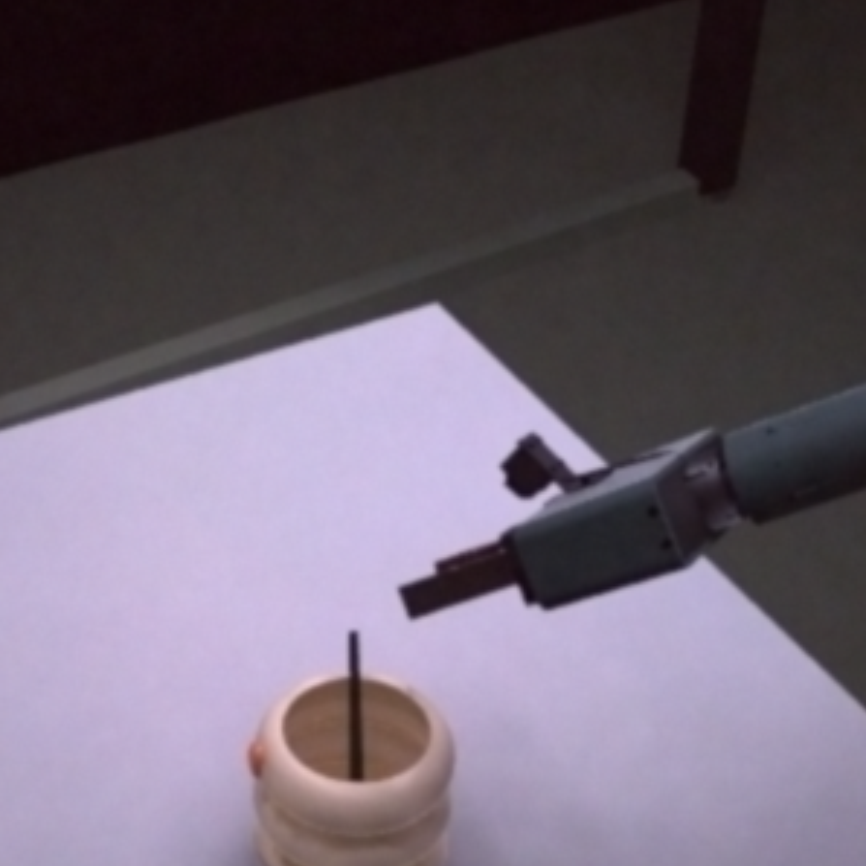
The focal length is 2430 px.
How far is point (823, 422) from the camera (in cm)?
113.7
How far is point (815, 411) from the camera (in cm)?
114.4
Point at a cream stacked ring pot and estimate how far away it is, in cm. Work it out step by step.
Position in the image: (347, 826)
Opposite edges: (253, 796), (450, 796)
Apparent span = 450 - 253 = 197 px
Actual span ≈ 10.4 cm
Depth = focal length * actual span / apparent span = 2430 * 10.4 / 197 = 128.3 cm
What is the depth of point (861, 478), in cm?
113.5
